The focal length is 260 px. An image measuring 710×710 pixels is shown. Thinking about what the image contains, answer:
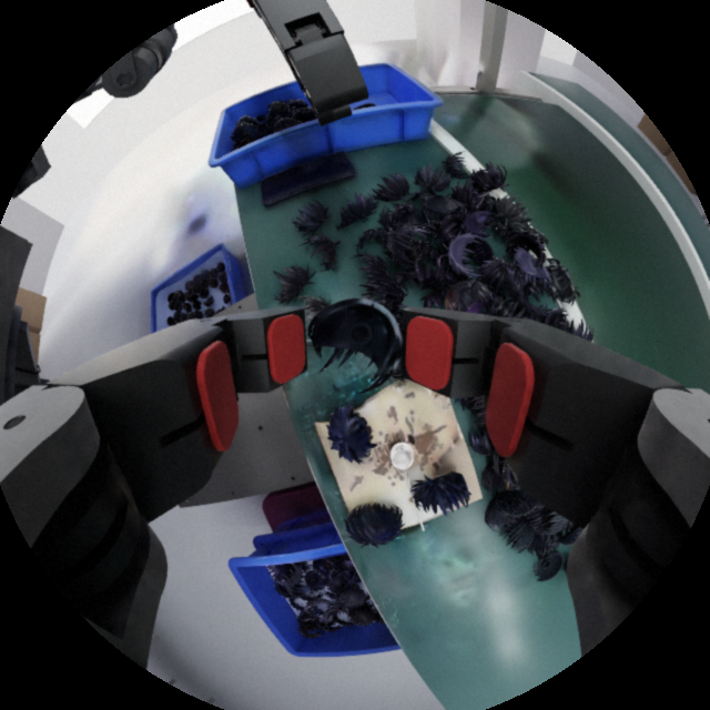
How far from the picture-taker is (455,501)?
215 millimetres

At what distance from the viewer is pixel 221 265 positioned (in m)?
1.074

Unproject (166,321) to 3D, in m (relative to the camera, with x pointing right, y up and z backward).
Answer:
(-0.954, 0.172, -1.076)

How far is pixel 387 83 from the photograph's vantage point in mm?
372

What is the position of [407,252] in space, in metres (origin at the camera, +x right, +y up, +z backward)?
(0.061, 0.118, -0.281)

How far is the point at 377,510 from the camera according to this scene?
9.71 inches

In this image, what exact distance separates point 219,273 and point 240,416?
0.840 meters

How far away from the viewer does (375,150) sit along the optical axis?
36.8 cm

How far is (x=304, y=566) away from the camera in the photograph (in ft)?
1.252

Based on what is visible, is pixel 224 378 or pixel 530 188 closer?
pixel 224 378

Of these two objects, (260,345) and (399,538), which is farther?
(399,538)

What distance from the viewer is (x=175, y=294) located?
3.622ft

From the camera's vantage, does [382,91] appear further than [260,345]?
Yes

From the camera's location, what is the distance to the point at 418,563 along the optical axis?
251 mm

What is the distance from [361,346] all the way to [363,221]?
260mm

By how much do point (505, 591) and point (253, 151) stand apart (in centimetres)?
78.9

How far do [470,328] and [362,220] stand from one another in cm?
30.0

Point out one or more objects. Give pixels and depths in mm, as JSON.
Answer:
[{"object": "toy wig", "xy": [353, 430], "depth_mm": 256}, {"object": "blue bin", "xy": [237, 286], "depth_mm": 1085}, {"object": "black back shell", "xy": [353, 325], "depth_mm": 155}]
